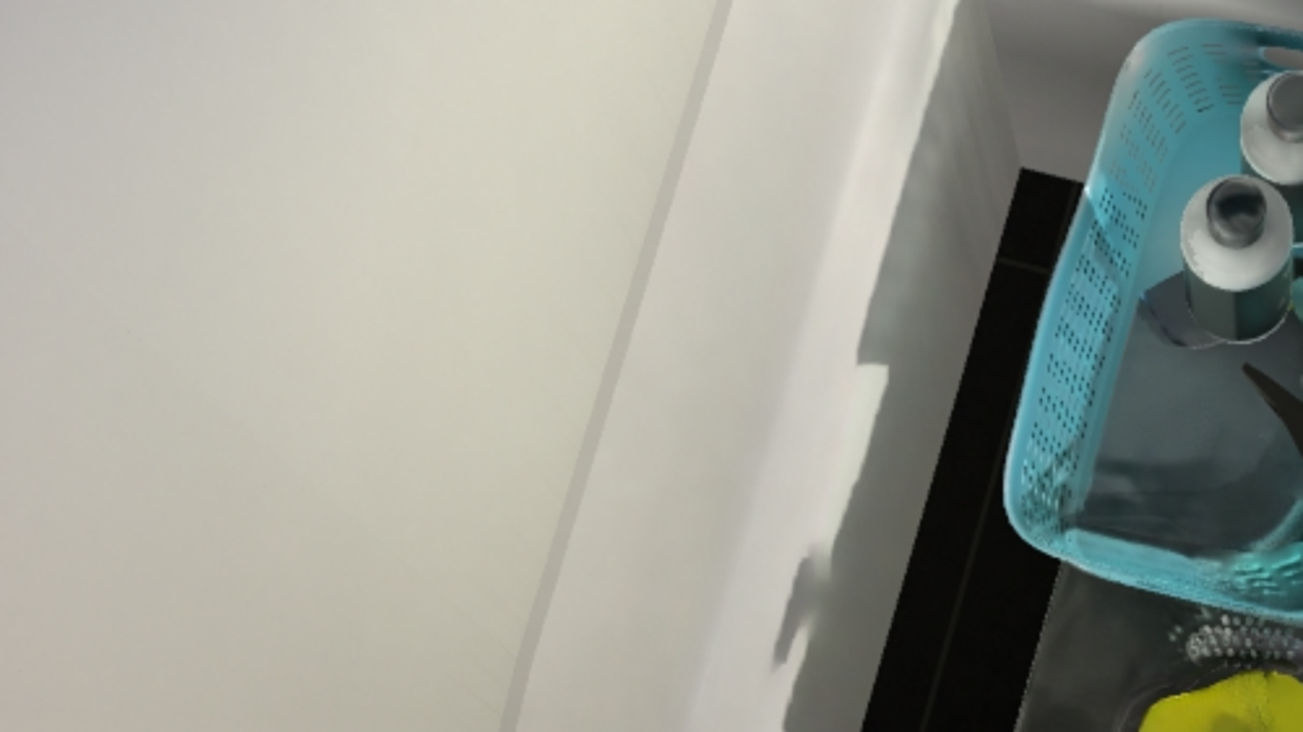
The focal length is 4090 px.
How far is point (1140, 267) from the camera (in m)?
2.00
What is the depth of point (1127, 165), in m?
1.96
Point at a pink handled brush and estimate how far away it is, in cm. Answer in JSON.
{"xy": [1275, 644], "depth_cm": 194.1}
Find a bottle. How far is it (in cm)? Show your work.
Pixel: (1257, 277)
Edge pixels: (1183, 259), (1291, 259)
Size in the image = 1291 − 1183 = 108 px
True size ≈ 5.0 cm
Depth = focal length × true size ÷ size in the image = 4090 × 5.0 ÷ 108 = 189.4 cm
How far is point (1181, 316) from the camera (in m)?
1.98
